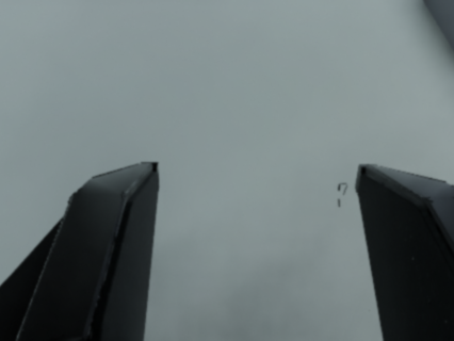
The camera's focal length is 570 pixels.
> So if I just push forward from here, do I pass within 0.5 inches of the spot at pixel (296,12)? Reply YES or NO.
NO.
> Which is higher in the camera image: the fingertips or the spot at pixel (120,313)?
The fingertips.
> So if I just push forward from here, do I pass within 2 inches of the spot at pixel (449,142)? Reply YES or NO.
NO.
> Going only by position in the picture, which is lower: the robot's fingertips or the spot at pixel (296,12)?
The robot's fingertips.
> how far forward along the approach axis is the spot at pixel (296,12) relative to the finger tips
Roughly 12.4 centimeters.
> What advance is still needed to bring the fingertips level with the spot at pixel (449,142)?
Roughly 8.5 centimeters.
